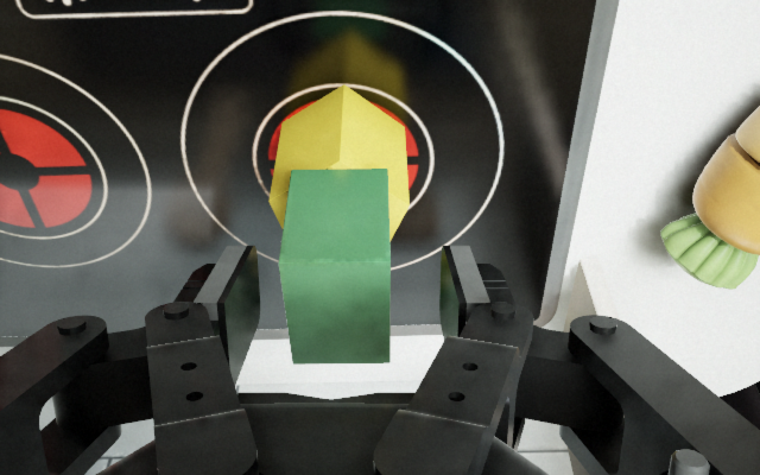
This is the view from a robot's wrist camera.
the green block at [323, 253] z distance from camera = 0.169 m
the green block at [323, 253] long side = 0.052 m
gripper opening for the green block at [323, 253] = 0.026 m
